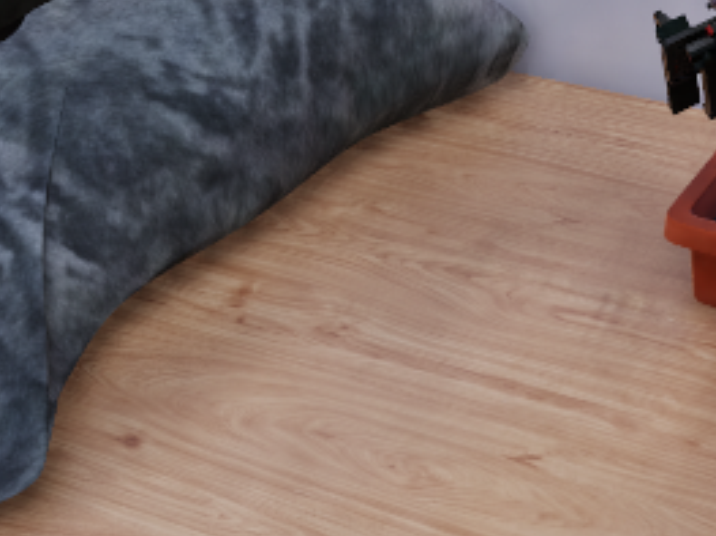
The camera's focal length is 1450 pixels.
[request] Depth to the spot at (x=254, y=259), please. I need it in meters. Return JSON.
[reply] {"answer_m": 1.16}
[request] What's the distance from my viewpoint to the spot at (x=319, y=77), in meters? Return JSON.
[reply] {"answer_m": 1.22}
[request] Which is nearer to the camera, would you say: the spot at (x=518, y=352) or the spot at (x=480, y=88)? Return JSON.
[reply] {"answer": "spot at (x=518, y=352)"}
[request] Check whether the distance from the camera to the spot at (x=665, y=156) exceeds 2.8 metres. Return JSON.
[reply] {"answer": false}
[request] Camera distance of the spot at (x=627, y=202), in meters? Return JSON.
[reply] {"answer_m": 1.20}
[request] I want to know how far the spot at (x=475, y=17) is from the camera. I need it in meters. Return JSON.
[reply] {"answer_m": 1.31}
